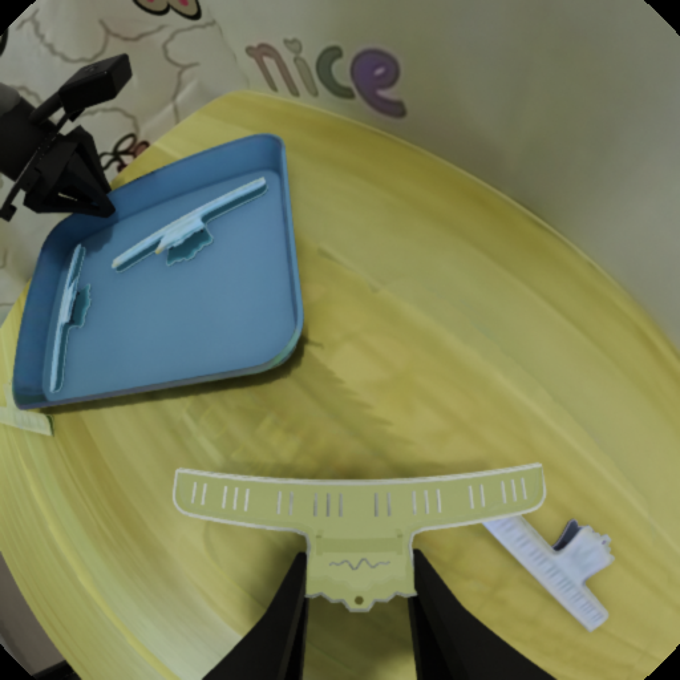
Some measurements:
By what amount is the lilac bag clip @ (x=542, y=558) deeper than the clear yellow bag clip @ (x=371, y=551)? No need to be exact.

It's 3 centimetres deeper.

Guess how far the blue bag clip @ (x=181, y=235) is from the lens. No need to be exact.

The blue bag clip @ (x=181, y=235) sits about 19 centimetres away.

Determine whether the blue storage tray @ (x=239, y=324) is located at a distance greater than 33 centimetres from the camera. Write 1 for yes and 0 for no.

0

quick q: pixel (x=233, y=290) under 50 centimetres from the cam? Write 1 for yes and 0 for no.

1

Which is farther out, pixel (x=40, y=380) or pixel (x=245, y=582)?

Probably pixel (x=40, y=380).

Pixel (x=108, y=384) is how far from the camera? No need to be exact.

18 centimetres or so.

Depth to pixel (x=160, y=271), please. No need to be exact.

Around 21 centimetres.

